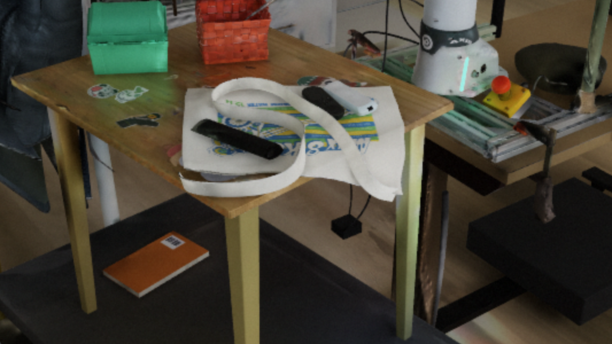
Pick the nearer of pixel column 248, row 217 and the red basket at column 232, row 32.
Pixel column 248, row 217.

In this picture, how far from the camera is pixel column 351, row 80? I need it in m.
1.57 m.

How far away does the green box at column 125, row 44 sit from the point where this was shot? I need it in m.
1.56 m.

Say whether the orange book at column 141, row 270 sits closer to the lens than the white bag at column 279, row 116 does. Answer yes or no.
No.

